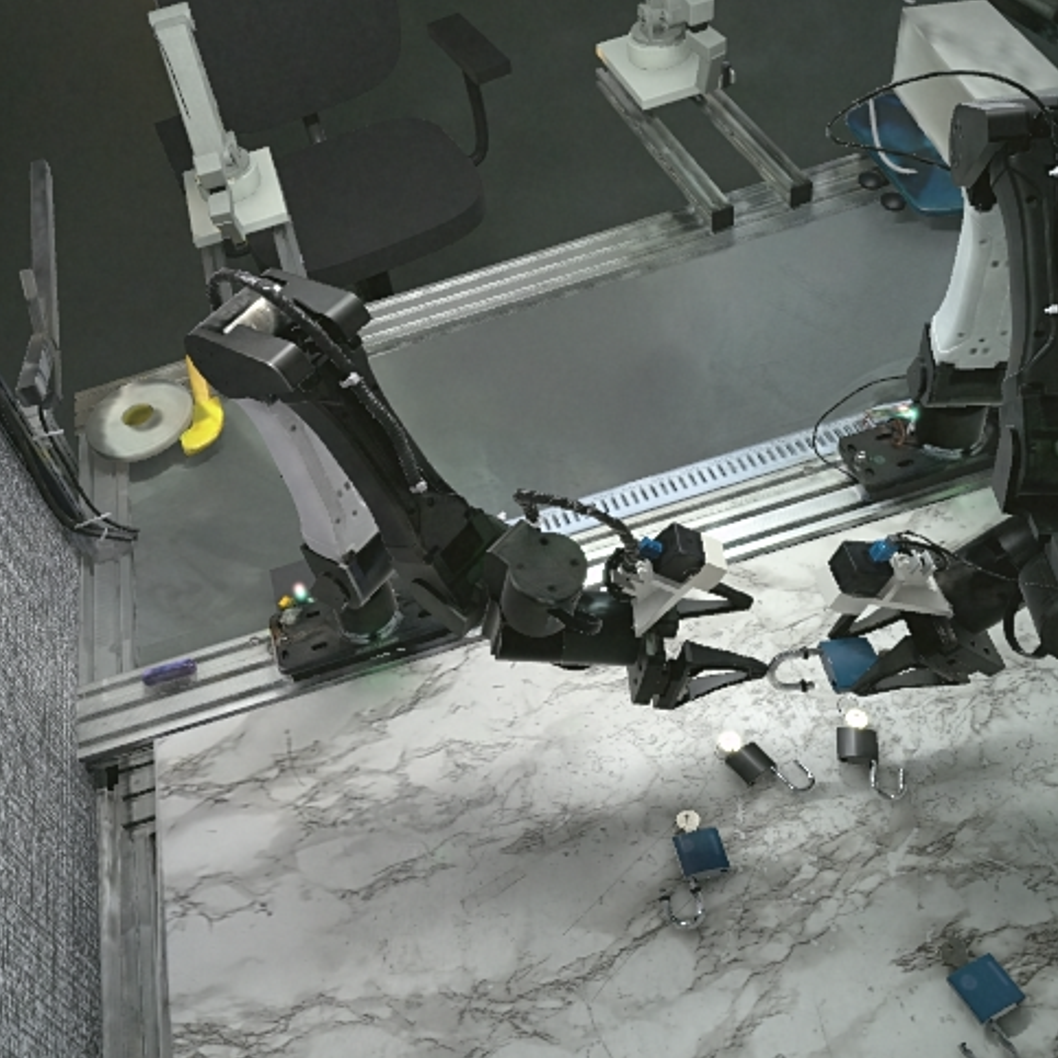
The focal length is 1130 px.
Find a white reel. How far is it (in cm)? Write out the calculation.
Position in the image: (139, 430)
Endpoints: (90, 445), (190, 394)
Span in pixels = √((190 - 90)² + (445 - 394)²) = 112 px
Physical span ≈ 13.9 cm
Depth = focal length · physical span / span in pixels = 1130 · 13.9 / 112 = 140.2 cm
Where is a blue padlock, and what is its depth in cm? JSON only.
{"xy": [835, 658], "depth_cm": 89.6}
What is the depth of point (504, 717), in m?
1.052
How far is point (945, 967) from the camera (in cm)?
83.1
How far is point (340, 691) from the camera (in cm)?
111.2
